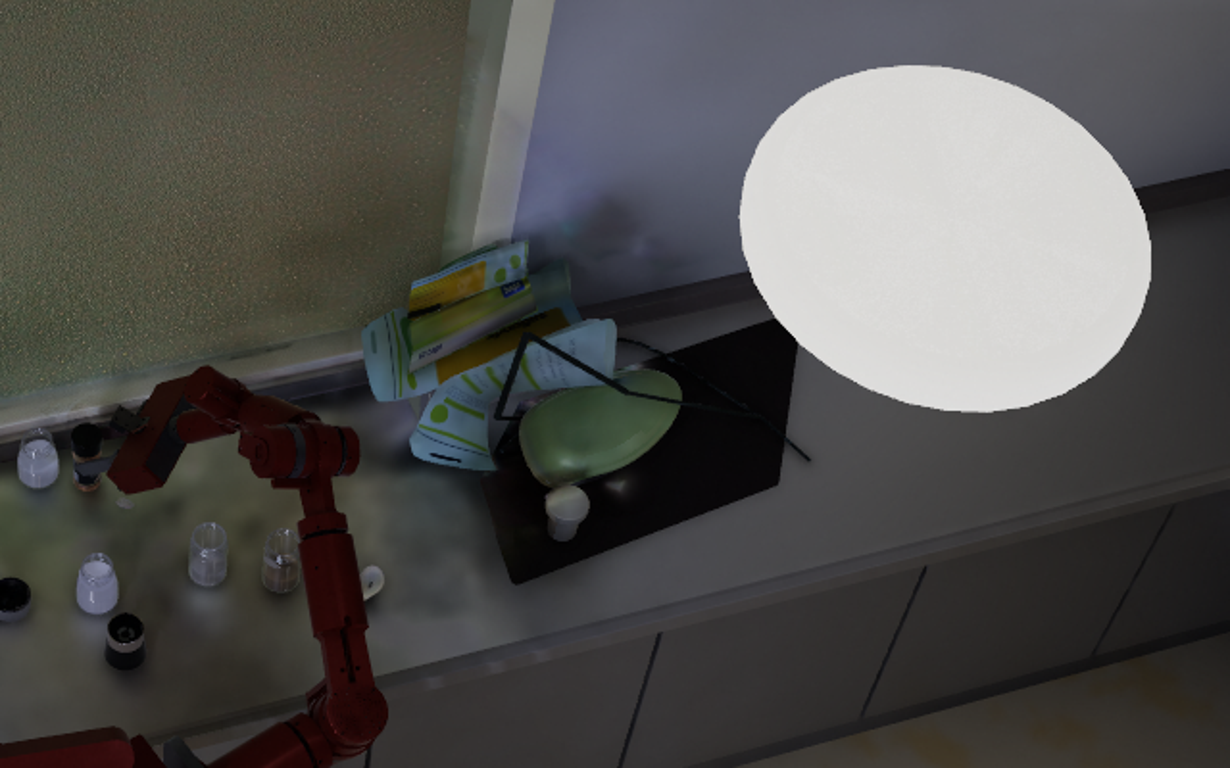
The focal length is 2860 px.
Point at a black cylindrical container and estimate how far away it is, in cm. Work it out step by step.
Position in the image: (118, 649)
Edge pixels: (124, 612), (124, 670)
Span in pixels = 670 - 612 = 58 px
True span ~ 7.6 cm
Depth = focal length * true span / span in pixels = 2860 * 7.6 / 58 = 374.8 cm
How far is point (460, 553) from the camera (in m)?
3.944
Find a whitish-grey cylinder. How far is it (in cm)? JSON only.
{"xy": [565, 517], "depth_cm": 391.6}
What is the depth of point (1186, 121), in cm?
436.2
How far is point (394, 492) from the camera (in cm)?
398.8
